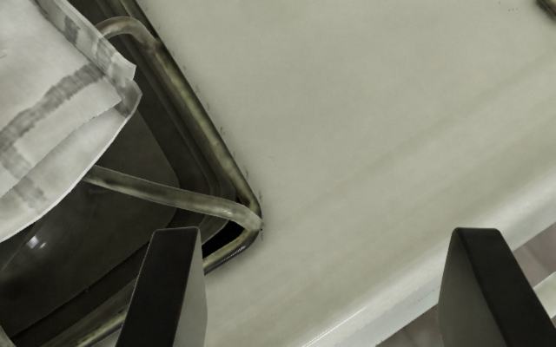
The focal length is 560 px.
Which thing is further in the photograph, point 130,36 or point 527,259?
point 527,259

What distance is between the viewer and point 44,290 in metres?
0.263

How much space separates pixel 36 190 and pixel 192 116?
0.473 feet

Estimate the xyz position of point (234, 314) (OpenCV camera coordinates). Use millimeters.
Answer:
(-19, 61, 241)

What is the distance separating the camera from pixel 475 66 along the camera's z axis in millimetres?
273

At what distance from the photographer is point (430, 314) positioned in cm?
111.5

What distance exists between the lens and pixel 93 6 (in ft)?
0.979

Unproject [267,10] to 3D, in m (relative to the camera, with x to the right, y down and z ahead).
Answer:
(-0.005, -0.082, 0.284)

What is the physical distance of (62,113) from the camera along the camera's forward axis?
0.393ft

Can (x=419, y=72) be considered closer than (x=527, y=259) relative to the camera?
Yes

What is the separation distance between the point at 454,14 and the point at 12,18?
21.7cm

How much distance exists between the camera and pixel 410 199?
9.98 inches

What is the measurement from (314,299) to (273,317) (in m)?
0.019

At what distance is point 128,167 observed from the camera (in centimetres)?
27.8

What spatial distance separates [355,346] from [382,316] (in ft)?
0.123

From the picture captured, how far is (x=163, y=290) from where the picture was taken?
76 millimetres

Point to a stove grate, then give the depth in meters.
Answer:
(153,44), 0.265 meters
